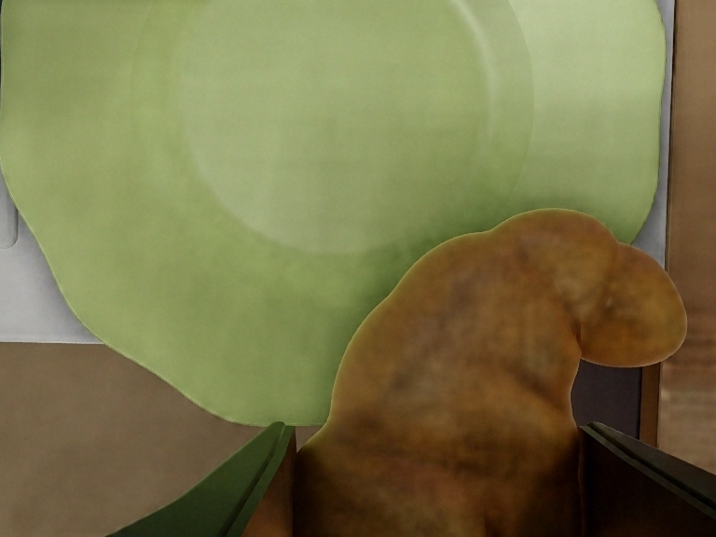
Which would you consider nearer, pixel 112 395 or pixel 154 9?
pixel 154 9

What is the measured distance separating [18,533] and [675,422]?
0.569ft

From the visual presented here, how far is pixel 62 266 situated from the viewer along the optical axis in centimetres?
14.5

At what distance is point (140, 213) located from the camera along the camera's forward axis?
0.147 meters

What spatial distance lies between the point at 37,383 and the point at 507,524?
18.1 centimetres

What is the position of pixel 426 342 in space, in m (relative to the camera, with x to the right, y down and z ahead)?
(0.007, 0.008, 0.106)

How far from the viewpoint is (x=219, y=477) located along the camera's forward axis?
0.084 metres

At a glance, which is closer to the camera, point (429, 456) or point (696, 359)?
point (429, 456)

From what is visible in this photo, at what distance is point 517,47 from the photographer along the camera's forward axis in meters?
0.149

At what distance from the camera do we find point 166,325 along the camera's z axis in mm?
147

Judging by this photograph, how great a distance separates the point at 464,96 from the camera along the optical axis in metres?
0.150

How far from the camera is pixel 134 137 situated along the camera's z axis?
0.484ft

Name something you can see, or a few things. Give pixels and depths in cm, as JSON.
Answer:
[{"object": "croissant", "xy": [447, 462], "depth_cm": 10.3}]

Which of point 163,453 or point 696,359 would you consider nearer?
point 696,359

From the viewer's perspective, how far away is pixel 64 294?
144 mm

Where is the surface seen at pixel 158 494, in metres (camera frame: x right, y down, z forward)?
(-0.051, 0.058, 0.255)

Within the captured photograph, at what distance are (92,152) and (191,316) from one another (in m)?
0.028

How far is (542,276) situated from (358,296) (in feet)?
0.151
